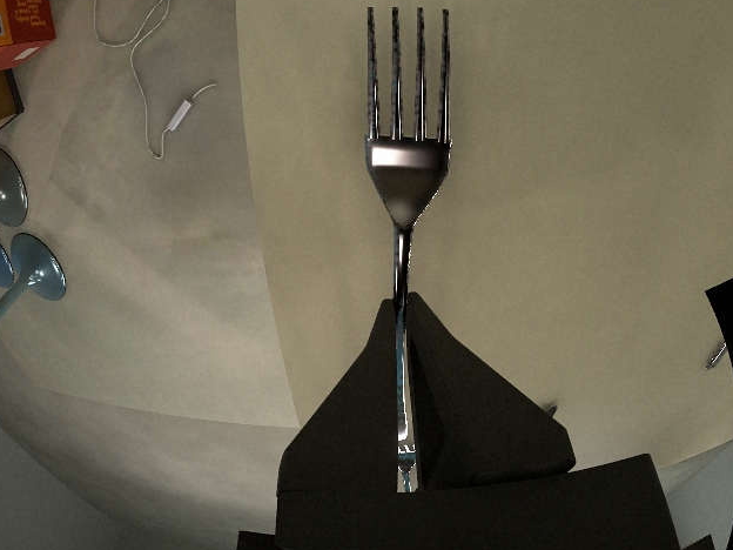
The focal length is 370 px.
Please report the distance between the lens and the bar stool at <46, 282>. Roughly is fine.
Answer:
41 inches.
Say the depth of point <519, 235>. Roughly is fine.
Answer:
6 inches.
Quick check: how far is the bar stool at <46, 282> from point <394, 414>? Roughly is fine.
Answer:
61 inches.
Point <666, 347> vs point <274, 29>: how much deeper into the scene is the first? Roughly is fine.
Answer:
4 inches.
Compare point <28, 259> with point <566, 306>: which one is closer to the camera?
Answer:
Point <566, 306>.
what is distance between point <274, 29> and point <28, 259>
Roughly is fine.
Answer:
59 inches.
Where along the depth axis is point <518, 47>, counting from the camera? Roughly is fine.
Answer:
4 inches.
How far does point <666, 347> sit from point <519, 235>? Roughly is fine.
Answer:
7 inches.
